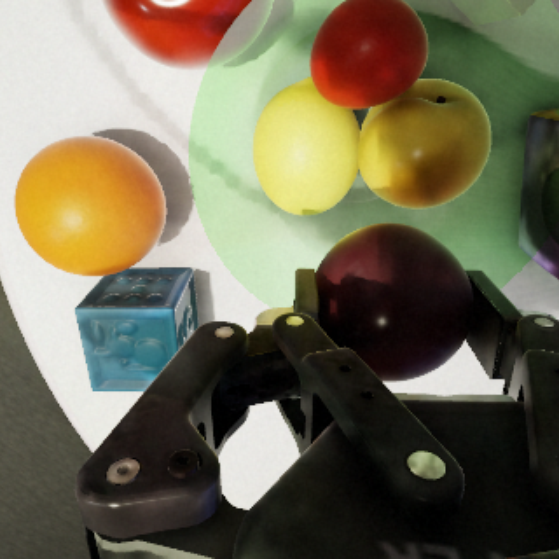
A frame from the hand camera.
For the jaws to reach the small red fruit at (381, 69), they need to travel 0.0 centimetres to the left, 7.4 centimetres up and 4.1 centimetres forward.
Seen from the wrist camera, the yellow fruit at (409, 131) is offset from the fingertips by 1.5 centimetres to the right.
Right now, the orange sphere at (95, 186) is 13.4 centimetres from the gripper tips.
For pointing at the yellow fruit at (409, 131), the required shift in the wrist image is up.
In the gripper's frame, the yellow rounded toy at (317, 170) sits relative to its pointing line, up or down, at 3.3 centimetres up.
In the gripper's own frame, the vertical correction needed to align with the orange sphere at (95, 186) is 2.6 centimetres up.
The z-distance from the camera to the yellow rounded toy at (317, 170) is 21.0 centimetres.
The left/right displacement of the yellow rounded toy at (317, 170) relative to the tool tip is 2.3 centimetres to the left.
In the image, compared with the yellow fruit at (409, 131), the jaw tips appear lower.
